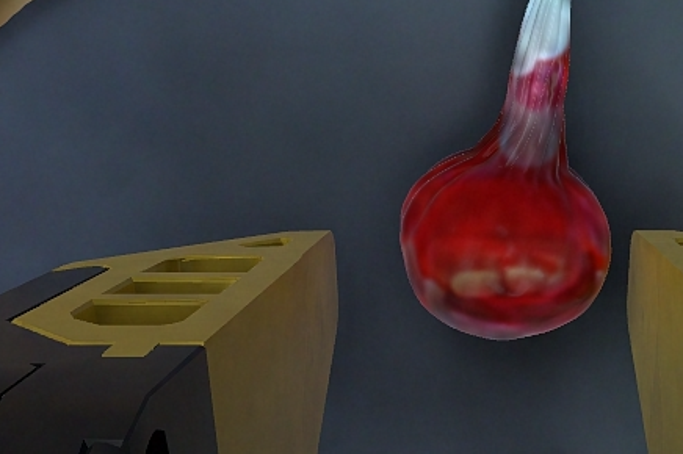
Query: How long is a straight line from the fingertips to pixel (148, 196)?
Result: 5.2 centimeters
